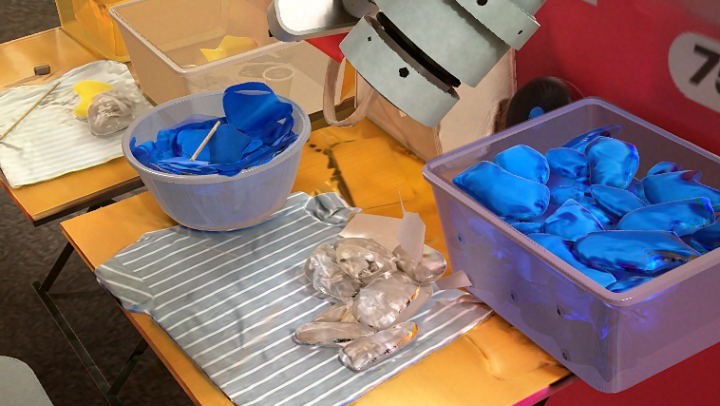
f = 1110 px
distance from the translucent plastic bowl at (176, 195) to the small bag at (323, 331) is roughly 28 cm
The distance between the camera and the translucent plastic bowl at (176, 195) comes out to 133 cm.
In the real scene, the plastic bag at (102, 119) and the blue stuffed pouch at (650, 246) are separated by 93 cm, point to point.
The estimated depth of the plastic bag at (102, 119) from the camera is 169 cm.
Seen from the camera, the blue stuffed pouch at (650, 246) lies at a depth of 108 cm.
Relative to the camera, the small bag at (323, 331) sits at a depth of 117 cm.
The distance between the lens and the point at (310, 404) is 110 cm.
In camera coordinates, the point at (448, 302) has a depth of 123 cm.
